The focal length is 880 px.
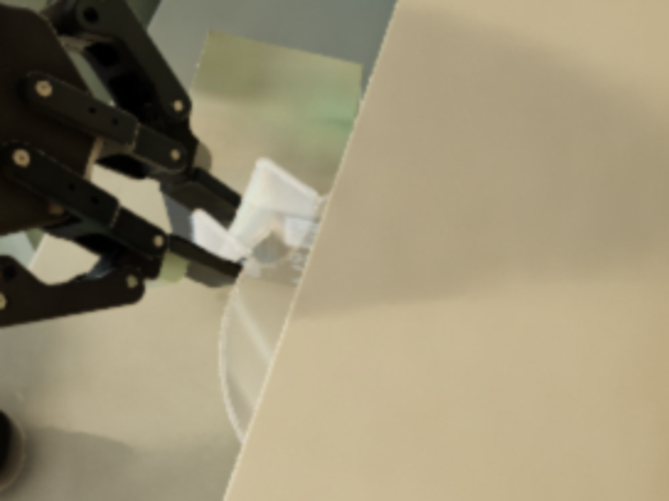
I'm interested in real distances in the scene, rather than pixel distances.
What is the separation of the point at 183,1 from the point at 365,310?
1.871 ft

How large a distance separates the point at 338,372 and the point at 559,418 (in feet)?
0.196

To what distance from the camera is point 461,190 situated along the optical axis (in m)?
0.254

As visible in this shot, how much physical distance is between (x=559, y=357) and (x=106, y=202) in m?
0.171

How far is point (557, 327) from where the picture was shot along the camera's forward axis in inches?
9.34

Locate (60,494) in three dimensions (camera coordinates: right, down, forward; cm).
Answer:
(-17.0, 15.5, 57.7)

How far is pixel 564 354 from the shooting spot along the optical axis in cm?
23.4

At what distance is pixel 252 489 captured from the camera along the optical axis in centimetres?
21.3

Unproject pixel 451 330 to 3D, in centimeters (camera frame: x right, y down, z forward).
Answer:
(3.2, 2.2, 23.5)

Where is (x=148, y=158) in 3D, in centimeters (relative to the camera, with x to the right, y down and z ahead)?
(-6.7, -3.4, 34.3)

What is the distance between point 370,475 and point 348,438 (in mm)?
11

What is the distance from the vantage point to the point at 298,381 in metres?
0.226

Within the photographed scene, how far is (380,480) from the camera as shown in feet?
0.709

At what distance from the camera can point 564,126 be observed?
0.873 feet

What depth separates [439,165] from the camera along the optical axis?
0.842ft

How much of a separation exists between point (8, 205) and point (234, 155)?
0.260 metres

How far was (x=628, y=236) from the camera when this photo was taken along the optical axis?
0.251 m
